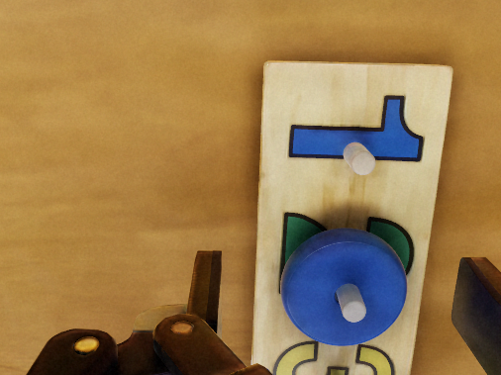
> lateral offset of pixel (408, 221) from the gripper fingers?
Right: 0.9 inches.
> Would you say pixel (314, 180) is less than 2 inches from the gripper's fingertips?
Yes.
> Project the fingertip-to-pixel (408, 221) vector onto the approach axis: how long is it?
Around 0.4 inches.
